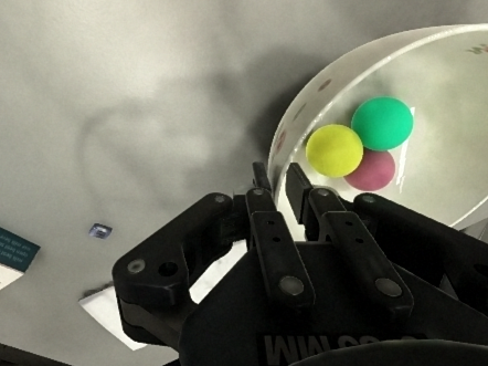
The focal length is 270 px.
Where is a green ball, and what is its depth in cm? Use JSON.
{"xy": [391, 122], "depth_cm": 18.0}
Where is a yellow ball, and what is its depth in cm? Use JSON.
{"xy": [322, 154], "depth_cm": 18.8}
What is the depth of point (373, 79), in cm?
19.7
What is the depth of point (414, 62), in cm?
18.5
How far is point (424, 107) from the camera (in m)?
0.213
